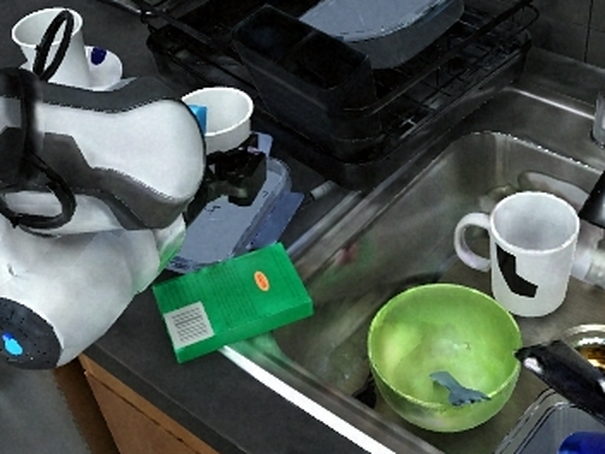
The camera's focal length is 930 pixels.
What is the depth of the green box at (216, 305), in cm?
83.1
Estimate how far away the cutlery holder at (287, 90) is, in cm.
92.5
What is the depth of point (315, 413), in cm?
76.0
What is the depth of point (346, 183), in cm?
93.1
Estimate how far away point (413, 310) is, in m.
0.92
